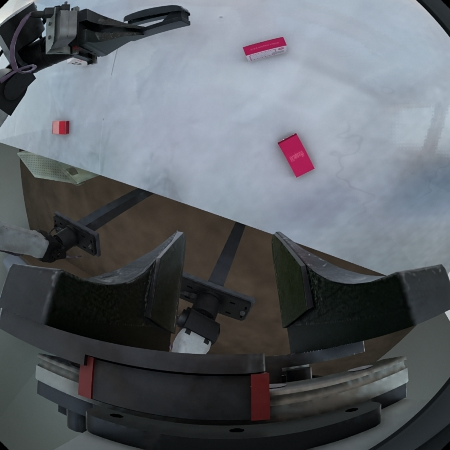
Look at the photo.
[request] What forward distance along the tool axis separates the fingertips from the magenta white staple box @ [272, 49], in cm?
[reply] about 28.2 cm
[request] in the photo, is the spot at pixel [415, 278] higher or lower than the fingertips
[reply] lower
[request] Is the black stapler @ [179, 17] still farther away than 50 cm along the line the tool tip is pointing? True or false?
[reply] false
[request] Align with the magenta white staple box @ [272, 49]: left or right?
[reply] right
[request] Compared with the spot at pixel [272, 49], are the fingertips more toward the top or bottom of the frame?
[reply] bottom
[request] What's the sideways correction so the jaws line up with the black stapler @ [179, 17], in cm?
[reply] left by 6.8 cm
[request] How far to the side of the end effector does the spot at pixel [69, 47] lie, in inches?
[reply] left by 8.4 in
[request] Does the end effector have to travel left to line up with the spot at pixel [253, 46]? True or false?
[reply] false
